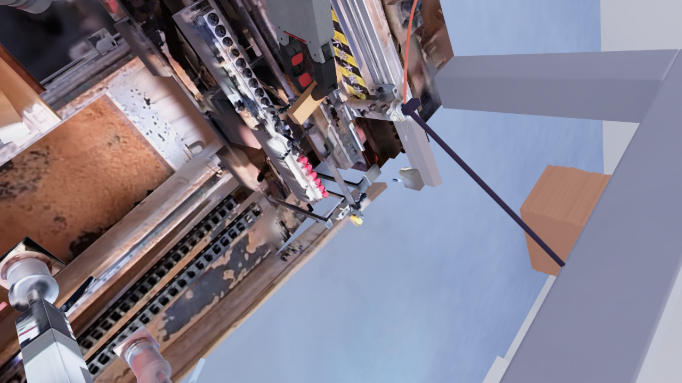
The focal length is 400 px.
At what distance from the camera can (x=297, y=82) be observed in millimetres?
1030

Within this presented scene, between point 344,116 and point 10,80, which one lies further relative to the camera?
point 344,116

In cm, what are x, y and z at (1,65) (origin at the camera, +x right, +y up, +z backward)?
(-57.1, 21.2, -66.9)

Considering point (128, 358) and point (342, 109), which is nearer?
point (128, 358)

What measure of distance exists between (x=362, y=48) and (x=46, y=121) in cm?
69.0

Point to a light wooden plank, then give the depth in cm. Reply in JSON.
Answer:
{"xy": [299, 111], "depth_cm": 101.4}

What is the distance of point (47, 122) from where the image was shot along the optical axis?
72.8 centimetres

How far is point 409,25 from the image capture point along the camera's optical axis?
917 mm

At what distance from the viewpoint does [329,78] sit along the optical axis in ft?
3.06

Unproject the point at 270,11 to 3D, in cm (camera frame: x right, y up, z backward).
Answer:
(-16.0, 41.1, -90.8)

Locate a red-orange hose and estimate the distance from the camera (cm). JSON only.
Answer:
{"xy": [408, 37], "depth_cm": 92.8}

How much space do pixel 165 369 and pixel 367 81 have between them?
843 mm

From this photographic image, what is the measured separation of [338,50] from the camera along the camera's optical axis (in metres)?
1.06

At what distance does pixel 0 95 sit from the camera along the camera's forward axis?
645 mm

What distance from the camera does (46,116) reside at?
72.4 cm

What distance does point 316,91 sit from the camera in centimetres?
98.4

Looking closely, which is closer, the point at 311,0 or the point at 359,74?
the point at 311,0

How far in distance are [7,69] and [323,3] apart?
57.1 cm

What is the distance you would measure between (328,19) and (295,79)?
0.23 metres
